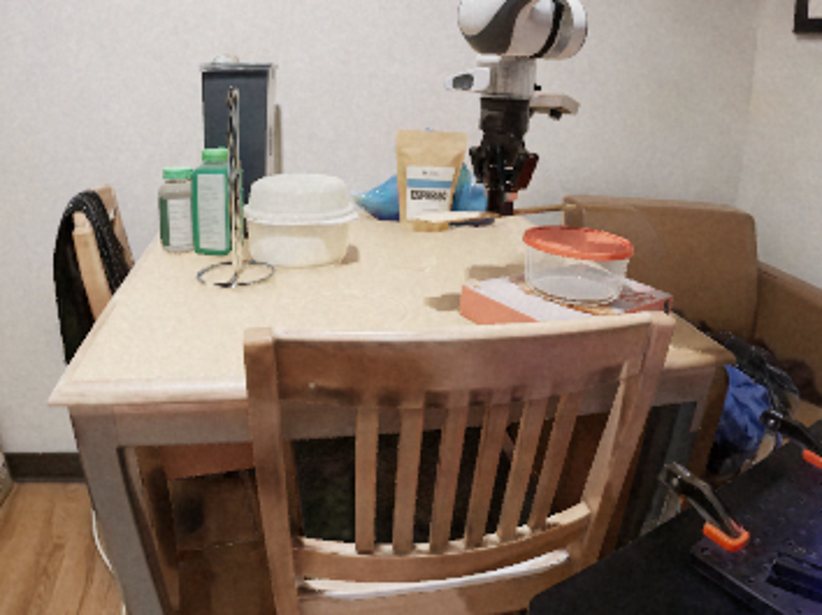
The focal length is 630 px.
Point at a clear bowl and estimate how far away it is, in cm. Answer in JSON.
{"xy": [595, 281], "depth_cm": 82.1}
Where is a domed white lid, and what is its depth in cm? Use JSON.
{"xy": [305, 207], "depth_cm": 102.6}
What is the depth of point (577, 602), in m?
0.45
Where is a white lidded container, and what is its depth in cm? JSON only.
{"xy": [321, 237], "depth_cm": 105.3}
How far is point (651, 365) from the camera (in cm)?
69.8
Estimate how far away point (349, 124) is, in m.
1.46
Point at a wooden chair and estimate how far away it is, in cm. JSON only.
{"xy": [437, 497], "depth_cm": 69.3}
